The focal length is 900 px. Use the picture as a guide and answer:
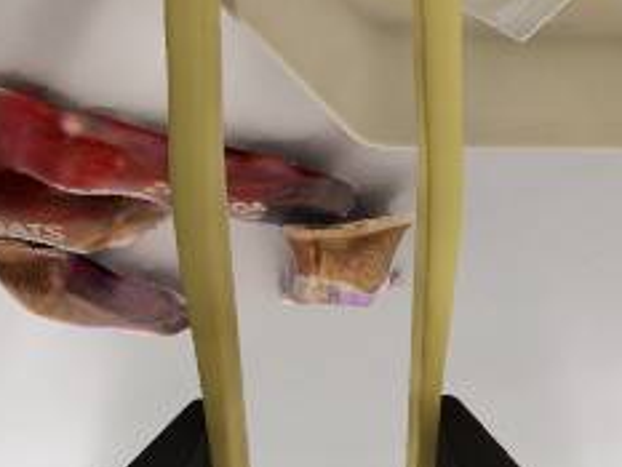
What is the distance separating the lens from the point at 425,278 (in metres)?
0.100

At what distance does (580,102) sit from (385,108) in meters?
0.042

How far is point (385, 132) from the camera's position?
0.184 metres

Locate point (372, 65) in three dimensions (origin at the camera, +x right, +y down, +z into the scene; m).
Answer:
(0.013, -0.036, 0.187)

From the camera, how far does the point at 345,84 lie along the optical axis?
6.99 inches

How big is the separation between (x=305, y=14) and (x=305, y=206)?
0.320 feet

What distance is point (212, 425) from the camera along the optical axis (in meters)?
0.106

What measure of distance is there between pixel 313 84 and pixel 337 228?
0.310 feet

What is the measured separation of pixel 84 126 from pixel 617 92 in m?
0.130

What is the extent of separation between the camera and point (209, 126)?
0.099m

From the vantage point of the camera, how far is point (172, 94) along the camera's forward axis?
9.4 centimetres

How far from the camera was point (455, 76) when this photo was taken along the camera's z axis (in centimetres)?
9.3

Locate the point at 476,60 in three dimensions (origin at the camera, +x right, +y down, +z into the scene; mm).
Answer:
(36, -37, 190)

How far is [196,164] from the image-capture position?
3.78 inches

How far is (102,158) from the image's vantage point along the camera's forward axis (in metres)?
0.233

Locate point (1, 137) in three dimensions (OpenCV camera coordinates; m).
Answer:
(-0.081, -0.026, 0.241)
